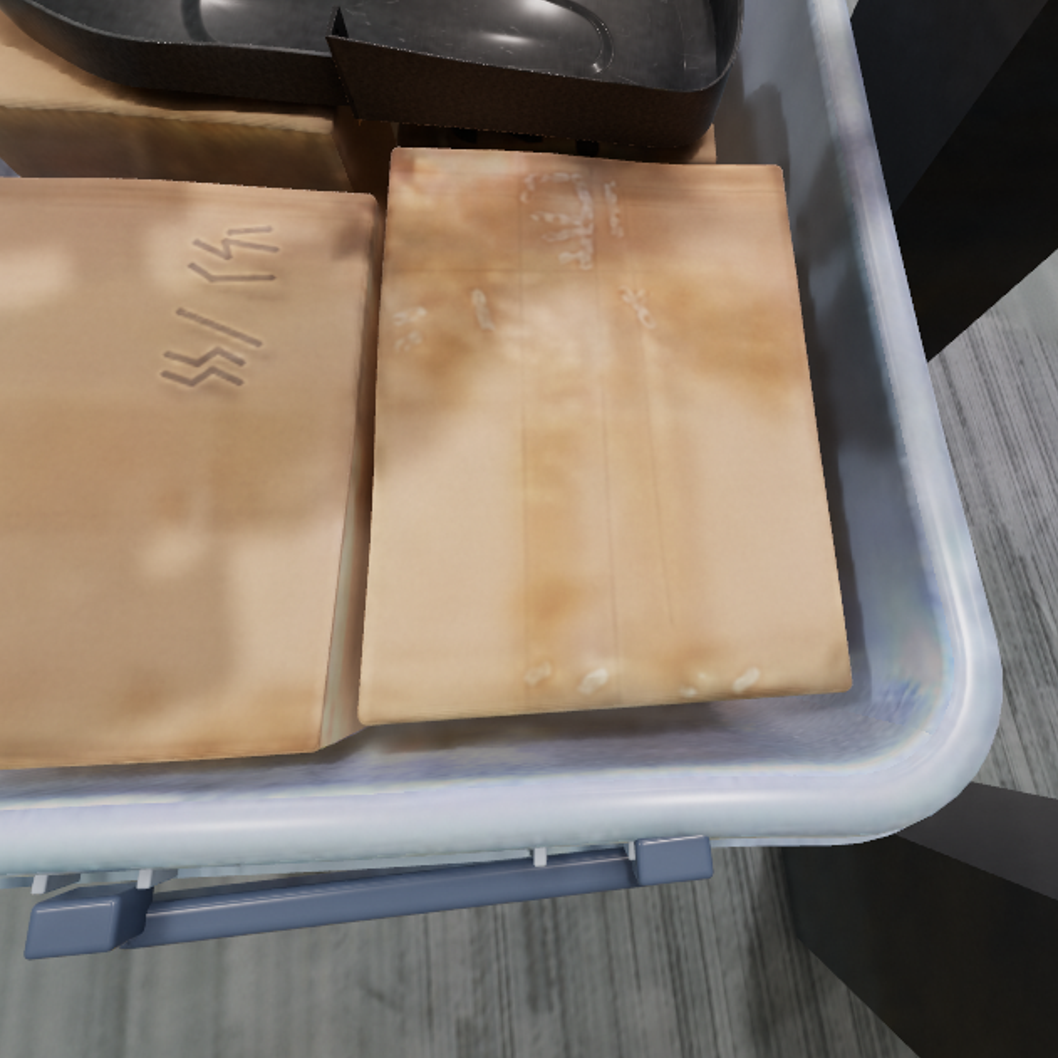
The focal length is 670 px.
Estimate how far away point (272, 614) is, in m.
0.220
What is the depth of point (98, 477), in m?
0.228
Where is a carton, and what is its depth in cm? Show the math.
Position in the image: (651, 425)
Opposite edges: (375, 437), (812, 406)
Span in pixels = √((812 − 375)² + (437 − 406)²) = 438 px
True span ≈ 16.2 cm
Distance from the camera = focal length × true span ÷ span in pixels = 670 × 16.2 ÷ 438 = 24.8 cm
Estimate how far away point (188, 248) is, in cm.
25.1
